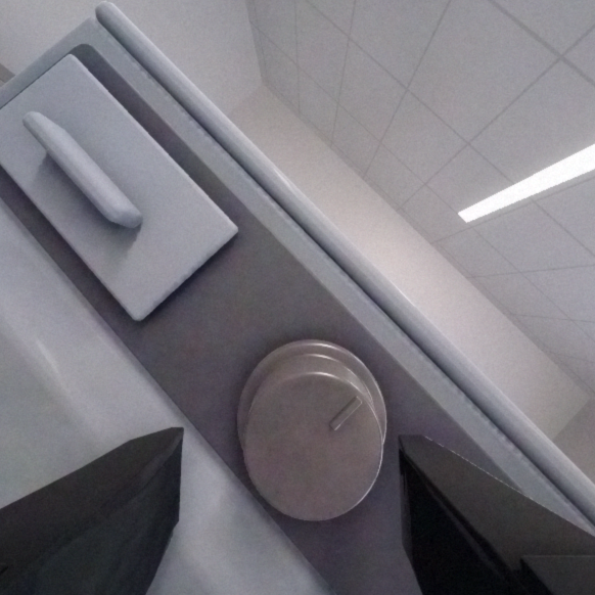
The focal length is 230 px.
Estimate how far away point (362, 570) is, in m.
0.076
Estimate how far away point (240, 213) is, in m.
0.088
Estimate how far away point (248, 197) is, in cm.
9.2
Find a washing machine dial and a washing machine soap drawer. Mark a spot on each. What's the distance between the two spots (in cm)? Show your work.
Washing machine dial: pixel (295, 432), depth ≈ 6.3 cm
Washing machine soap drawer: pixel (131, 194), depth ≈ 8.5 cm
Difference across the image ≈ 9.5 cm
Depth difference = 8.5 - 6.3 = 2.2 cm
Total distance = sqrt(difference across the image^2 + depth difference^2) = sqrt(9.5^2 + 2.2^2) = 9.8 cm
